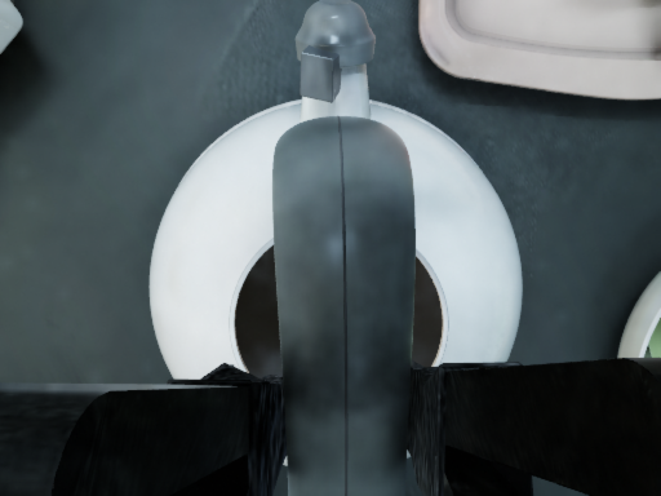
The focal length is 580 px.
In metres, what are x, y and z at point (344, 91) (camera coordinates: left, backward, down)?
(-0.003, -0.147, -0.040)

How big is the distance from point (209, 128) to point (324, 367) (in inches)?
5.59

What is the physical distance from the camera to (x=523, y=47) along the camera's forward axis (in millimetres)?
199

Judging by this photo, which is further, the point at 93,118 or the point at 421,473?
the point at 93,118

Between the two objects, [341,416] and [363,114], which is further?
[363,114]

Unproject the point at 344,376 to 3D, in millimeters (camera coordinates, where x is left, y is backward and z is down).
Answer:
(-2, -91, 20)

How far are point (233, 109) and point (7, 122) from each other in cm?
8.3

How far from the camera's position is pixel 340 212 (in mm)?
93

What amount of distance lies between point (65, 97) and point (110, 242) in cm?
5.5

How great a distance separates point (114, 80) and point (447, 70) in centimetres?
11.9

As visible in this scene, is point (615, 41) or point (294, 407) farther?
point (615, 41)

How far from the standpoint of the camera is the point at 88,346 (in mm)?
224

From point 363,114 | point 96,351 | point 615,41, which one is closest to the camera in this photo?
point 363,114

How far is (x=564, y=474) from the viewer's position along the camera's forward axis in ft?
0.158

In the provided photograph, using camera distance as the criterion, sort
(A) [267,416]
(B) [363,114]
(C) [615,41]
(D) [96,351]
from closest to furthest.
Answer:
(A) [267,416] → (B) [363,114] → (C) [615,41] → (D) [96,351]

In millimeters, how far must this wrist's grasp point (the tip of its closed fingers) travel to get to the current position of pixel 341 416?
18

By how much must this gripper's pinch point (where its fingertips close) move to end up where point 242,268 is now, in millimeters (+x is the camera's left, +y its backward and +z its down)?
(25, -33, -22)

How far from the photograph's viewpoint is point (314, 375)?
0.302 ft

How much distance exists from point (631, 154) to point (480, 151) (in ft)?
0.183

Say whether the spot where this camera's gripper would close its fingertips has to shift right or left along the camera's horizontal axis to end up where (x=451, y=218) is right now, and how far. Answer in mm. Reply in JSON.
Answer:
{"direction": "right", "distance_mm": 28}

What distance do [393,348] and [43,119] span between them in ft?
0.579

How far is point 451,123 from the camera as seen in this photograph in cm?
21.1

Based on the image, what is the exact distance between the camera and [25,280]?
0.722 ft

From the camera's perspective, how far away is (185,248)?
0.154 meters

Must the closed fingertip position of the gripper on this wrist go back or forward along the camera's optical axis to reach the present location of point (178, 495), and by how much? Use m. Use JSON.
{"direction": "back", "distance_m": 0.029}

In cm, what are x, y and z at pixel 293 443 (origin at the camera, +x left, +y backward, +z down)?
(0.6, -9.7, 3.3)

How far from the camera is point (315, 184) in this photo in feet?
0.316
